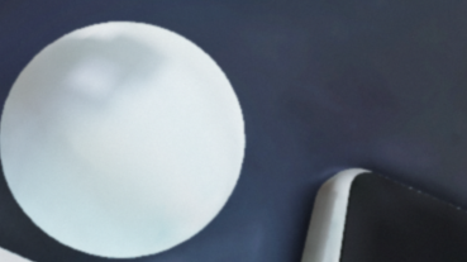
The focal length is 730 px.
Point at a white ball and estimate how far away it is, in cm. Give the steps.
Pixel: (153, 123)
Endpoints: (121, 21), (121, 258)
Size in the image = 258 - 21 = 237 px
Physical size ≈ 5.5 cm
Depth = focal length × physical size / size in the image = 730 × 5.5 / 237 = 16.9 cm
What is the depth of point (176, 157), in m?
0.16
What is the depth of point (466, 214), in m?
0.24
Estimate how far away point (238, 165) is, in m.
0.18
